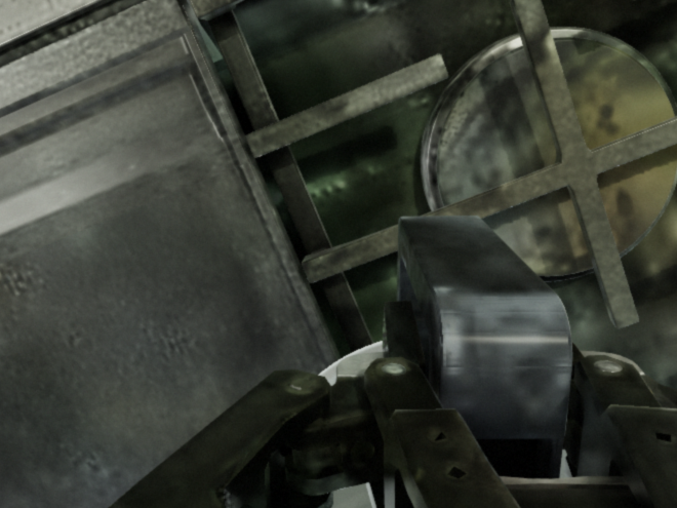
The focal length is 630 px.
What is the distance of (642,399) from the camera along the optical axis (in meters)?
0.11

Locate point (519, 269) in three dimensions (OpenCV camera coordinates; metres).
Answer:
(0.042, 0.004, 0.144)

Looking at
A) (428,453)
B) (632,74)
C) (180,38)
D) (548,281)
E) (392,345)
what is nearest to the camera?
(428,453)

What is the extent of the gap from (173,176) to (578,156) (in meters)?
0.17

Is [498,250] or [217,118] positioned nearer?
[498,250]

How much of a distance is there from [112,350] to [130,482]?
7.2 cm

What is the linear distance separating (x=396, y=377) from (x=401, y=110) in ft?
0.70

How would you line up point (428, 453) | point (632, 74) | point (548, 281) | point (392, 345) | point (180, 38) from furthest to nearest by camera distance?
point (548, 281)
point (632, 74)
point (180, 38)
point (392, 345)
point (428, 453)

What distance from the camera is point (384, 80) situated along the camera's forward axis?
0.835 feet

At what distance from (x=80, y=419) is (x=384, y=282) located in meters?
0.17

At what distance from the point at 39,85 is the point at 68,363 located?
0.424 feet

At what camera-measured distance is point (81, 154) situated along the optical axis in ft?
0.91

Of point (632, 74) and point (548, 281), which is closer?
point (632, 74)

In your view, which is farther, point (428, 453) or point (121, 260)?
point (121, 260)

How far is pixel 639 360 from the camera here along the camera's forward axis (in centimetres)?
33.9

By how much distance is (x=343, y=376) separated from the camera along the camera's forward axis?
132 mm

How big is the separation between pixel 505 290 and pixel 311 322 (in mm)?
166

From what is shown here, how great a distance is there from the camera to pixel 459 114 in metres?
0.29

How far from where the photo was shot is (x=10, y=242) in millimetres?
286

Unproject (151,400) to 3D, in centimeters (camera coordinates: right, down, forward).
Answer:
(-9.1, 7.1, 30.4)

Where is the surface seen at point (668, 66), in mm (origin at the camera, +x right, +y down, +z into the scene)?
(158, -90, 300)

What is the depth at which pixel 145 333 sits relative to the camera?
0.29 meters

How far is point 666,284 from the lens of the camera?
32.8 centimetres
